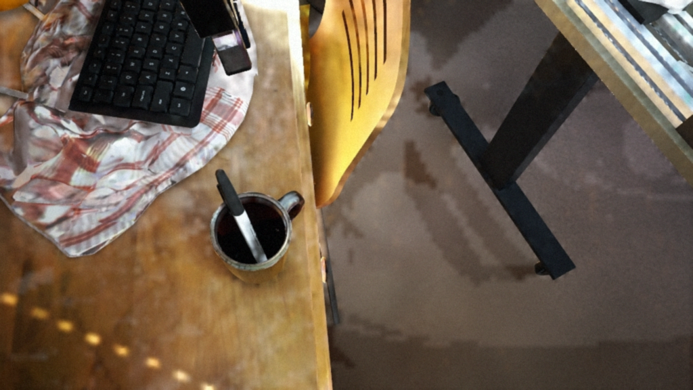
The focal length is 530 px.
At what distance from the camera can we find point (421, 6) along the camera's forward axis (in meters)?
1.686

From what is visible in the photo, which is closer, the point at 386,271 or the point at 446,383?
the point at 446,383

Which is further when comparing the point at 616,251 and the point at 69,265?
the point at 616,251

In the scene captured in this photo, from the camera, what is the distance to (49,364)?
50.9 cm

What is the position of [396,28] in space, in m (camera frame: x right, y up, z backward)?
(0.063, 0.211, -0.675)

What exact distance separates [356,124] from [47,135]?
402 mm

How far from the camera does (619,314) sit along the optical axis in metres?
1.341

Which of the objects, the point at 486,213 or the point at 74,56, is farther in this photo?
the point at 486,213

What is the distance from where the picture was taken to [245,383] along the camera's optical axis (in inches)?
20.43

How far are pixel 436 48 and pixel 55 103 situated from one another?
1.237 meters

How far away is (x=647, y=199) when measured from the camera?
1.481m

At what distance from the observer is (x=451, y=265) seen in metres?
1.352

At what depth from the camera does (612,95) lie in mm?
1615

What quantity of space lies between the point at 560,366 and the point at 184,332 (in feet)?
3.419

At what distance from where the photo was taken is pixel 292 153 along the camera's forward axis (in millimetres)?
623

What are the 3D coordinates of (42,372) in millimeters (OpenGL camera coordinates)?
(-290, -169, -506)

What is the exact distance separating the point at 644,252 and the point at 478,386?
1.951 ft

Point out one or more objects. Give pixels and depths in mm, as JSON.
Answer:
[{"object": "utensil", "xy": [255, 245], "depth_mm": 522}]
